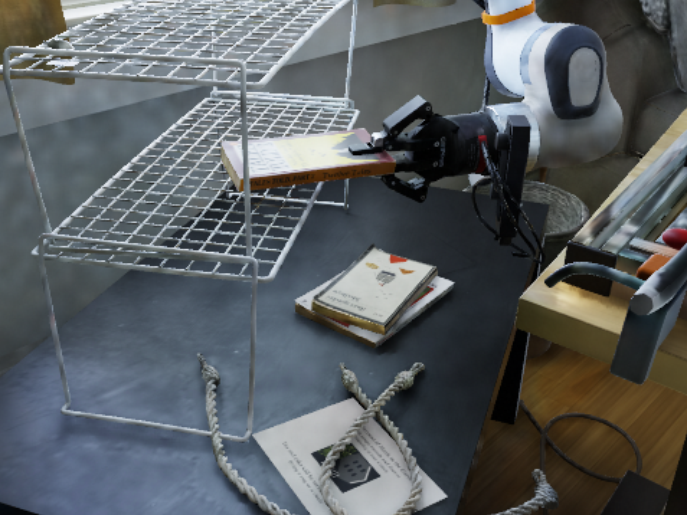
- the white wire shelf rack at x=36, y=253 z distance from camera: 0.812 m
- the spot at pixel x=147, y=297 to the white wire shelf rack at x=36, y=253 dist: 0.300 m
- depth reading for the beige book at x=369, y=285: 1.088 m
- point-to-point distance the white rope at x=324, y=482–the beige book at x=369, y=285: 0.355 m
